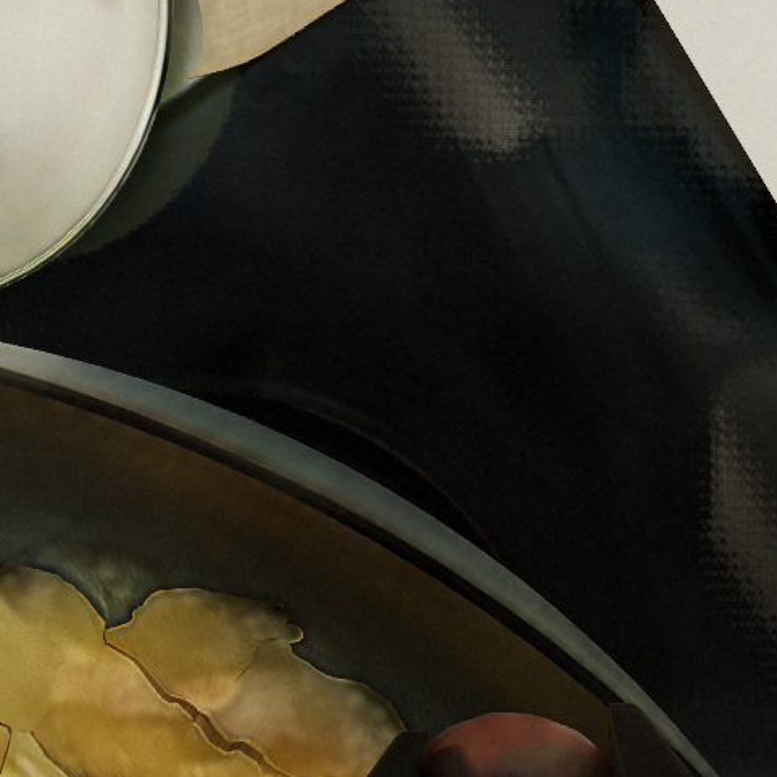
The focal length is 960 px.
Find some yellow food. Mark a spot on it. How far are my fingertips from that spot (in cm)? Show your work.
Where the fingertips would meet: pixel (518, 761), depth ≈ 10.4 cm
Yellow food: pixel (189, 631), depth ≈ 24.0 cm
Forward = object depth − fingertip depth = 24.0 − 10.4 = 13.6 cm
Right of the fingertips ≈ -8.2 cm
Down from the fingertips ≈ 3.4 cm
Total distance = √(forward² + right² + down²) = √(13.6² + (-8.2)² + 3.4²) = 16.2 cm
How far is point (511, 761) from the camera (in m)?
0.093
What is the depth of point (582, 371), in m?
0.282
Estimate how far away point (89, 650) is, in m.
0.245
